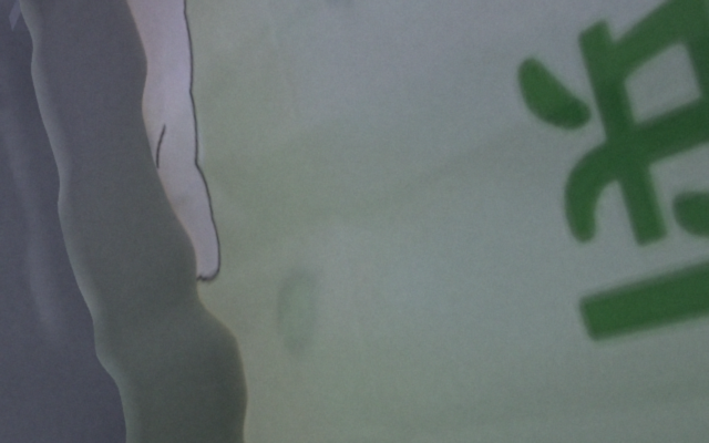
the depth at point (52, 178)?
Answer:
Roughly 5.9ft from the viewpoint.
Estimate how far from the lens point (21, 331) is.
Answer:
Somewhere near 5.6ft.
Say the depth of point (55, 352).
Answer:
Close to 5.7ft.
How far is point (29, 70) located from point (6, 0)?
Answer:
The distance is about 0.5ft.
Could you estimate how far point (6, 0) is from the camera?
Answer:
Roughly 6.1ft from the viewpoint.
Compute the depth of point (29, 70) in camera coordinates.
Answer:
Approximately 6.0ft.
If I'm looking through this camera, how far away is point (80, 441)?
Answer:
Roughly 5.6ft.
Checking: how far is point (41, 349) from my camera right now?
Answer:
5.7ft, roughly.
